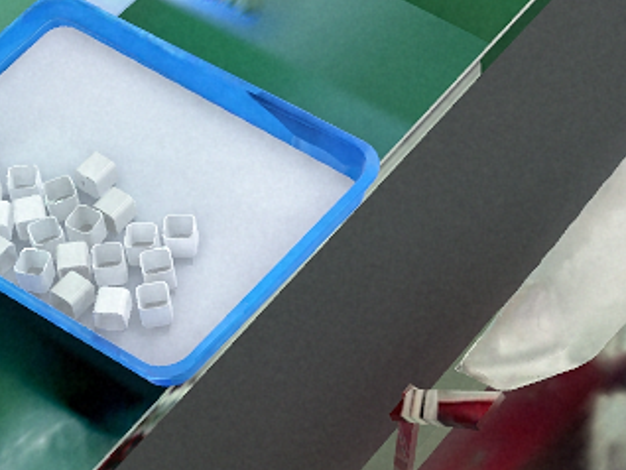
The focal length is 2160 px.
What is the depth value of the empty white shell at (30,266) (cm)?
Roughly 204 centimeters.

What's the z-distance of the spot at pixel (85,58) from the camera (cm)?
Approximately 220 centimeters.

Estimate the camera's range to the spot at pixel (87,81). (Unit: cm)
Close to 218 centimeters.

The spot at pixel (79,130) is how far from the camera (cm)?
Its depth is about 214 centimeters.

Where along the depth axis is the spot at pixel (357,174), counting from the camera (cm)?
Looks like 207 centimeters.

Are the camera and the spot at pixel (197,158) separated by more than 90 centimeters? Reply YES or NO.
YES

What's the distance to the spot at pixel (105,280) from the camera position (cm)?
It's roughly 201 centimeters from the lens.

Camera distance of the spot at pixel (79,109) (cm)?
That's 216 centimeters.

